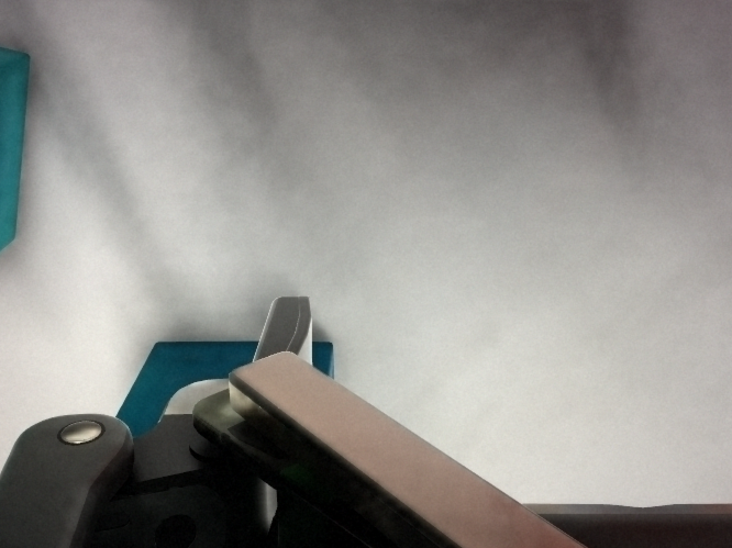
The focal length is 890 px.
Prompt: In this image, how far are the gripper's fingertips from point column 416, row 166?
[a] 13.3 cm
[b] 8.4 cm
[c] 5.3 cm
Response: [b]

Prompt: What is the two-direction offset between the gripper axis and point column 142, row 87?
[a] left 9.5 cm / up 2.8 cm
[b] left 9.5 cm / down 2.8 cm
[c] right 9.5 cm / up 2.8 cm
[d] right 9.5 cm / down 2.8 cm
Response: [a]

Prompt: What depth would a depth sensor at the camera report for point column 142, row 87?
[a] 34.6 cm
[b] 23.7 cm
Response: [b]

